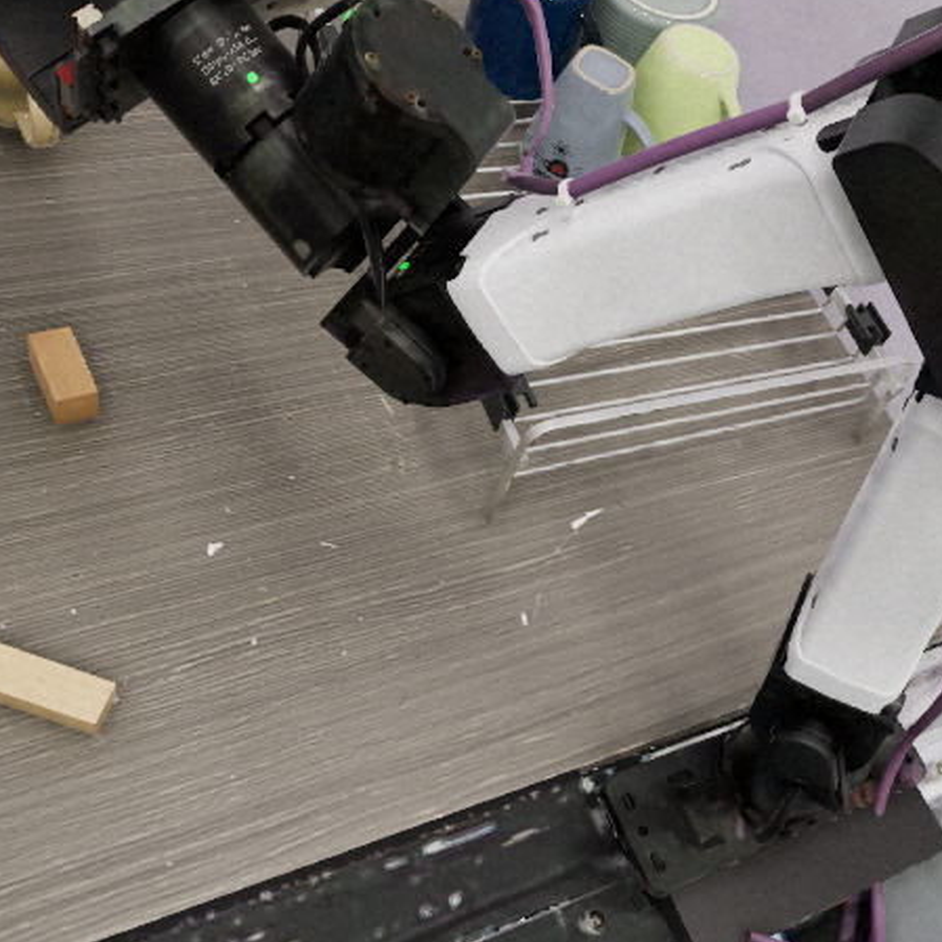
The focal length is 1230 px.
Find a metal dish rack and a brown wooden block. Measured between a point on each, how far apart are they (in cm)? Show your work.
Metal dish rack: at (515, 447), depth ≈ 72.1 cm
Brown wooden block: at (63, 370), depth ≈ 70.8 cm
Difference across the image ≈ 26.2 cm
Depth difference = 72.1 − 70.8 = 1.3 cm
Straight-line distance = √(difference across the image² + depth difference²) = √(26.2² + 1.3²) = 26.2 cm
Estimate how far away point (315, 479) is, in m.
0.750
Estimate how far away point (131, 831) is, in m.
0.608
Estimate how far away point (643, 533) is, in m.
0.805
